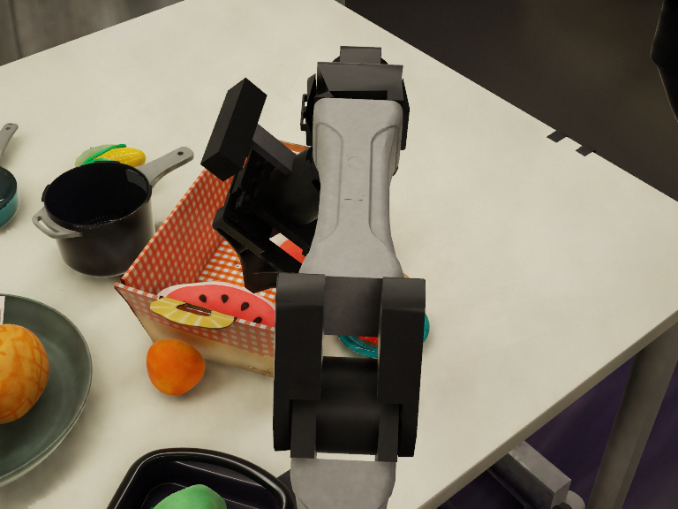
Could you estimate how far the point at column 170, row 382 is from the camera (centimetres)? No need to be exact. Return JSON.
=> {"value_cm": 98}
Could you estimate how far the black pot near column 118, row 201 is from the camera (centimetres)? No need to be exact. Return JSON.
=> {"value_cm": 118}
Could you estimate how far the teal cookware near column 8, row 208 is from the camera (centimetres)? No need to be exact. Return JSON.
=> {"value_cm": 117}
Could you estimate how far the point at column 605, row 474 is from the camera (centimetres)? No need to be exact. Return JSON.
=> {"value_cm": 148}
